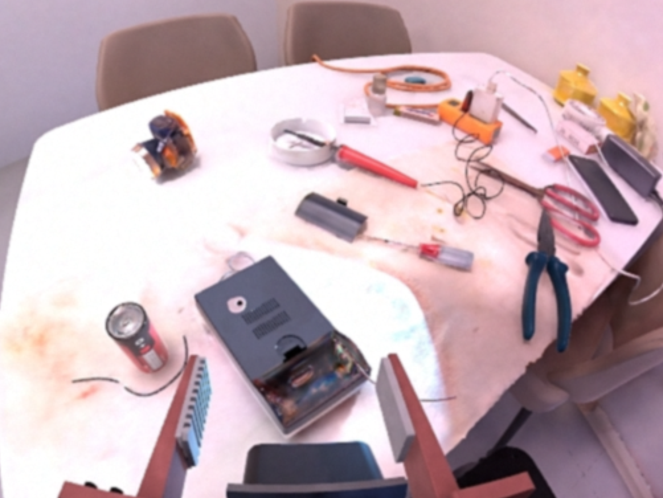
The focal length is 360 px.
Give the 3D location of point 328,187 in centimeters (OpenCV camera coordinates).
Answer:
(-0.3, -7.1, 41.7)

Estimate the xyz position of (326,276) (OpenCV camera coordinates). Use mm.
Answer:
(-5, 25, 330)

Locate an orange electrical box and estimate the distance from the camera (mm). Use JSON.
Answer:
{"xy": [475, 126], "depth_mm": 524}

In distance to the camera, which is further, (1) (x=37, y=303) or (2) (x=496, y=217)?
(2) (x=496, y=217)

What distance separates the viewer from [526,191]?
0.444 m

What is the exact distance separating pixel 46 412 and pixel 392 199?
16.04 inches

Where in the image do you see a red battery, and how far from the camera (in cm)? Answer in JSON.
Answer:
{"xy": [138, 326], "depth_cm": 21.6}

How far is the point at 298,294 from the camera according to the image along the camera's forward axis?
27.4 cm

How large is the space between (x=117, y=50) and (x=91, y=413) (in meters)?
0.889

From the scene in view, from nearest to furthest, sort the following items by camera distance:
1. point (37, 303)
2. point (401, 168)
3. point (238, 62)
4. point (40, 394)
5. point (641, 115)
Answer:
1. point (40, 394)
2. point (37, 303)
3. point (401, 168)
4. point (641, 115)
5. point (238, 62)

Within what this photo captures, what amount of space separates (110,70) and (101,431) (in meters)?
0.866

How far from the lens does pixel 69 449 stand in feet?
0.634

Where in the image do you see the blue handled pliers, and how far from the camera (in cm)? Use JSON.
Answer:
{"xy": [545, 254], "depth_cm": 34.8}

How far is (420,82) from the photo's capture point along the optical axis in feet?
2.127

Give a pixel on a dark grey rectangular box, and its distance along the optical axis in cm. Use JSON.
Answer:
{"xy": [244, 303], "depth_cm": 26.3}

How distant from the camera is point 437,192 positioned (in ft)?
1.402

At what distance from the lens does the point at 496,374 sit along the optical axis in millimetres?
275

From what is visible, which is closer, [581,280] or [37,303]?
[37,303]

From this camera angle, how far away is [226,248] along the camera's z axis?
343mm

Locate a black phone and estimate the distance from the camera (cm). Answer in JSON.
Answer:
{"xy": [592, 168], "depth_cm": 51.4}

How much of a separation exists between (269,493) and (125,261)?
0.341 m

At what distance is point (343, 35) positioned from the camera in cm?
100.3

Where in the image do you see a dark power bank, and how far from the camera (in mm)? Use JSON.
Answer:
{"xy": [613, 146], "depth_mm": 525}
